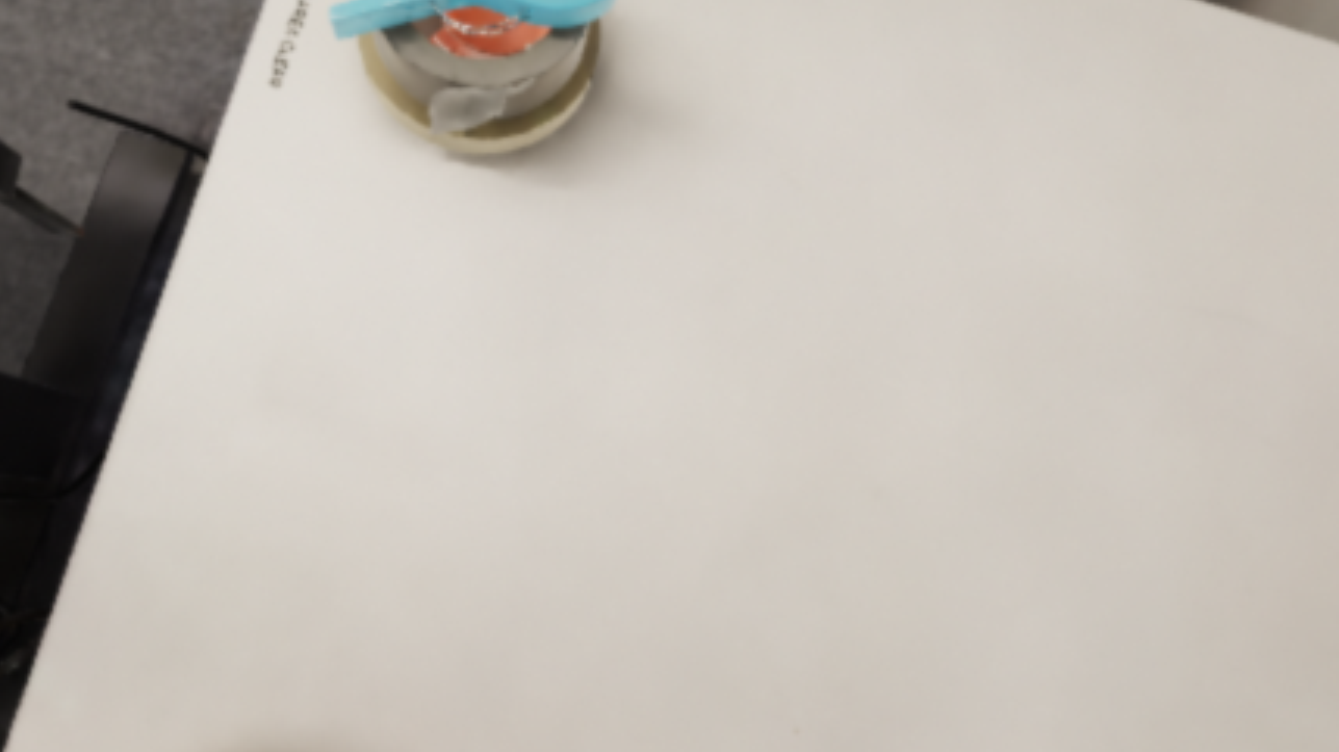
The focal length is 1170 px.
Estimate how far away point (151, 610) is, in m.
0.50
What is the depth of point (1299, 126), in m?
0.69
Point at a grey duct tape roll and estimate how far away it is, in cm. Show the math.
Location: (472, 82)
Edge pixels: (396, 78), (568, 78)
Size in the image = 568 - 396 = 172 px
Actual size ≈ 7.8 cm
Distance from the camera = focal length * actual size / size in the image = 1170 * 7.8 / 172 = 53.1 cm
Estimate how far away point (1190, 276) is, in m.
0.65
